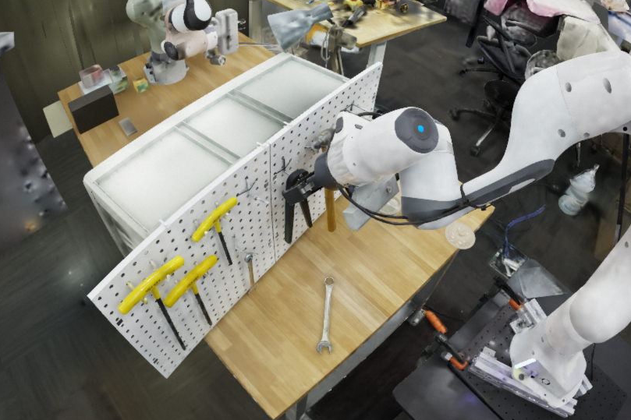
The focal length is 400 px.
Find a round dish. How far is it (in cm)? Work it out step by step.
Position in the image: (464, 239)
Endpoints: (445, 228), (474, 242)
Span in the image = √((474 − 445)² + (242 − 228)²) = 32 px
Physical span ≈ 9.6 cm
Distance = focal length × physical span / span in the image = 400 × 9.6 / 32 = 120.0 cm
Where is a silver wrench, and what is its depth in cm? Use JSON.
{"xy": [321, 345], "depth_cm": 86.4}
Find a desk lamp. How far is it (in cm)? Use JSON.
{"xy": [292, 23], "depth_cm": 91.6}
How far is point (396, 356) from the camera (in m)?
1.594
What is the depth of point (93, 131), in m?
1.247
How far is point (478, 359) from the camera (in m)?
0.833
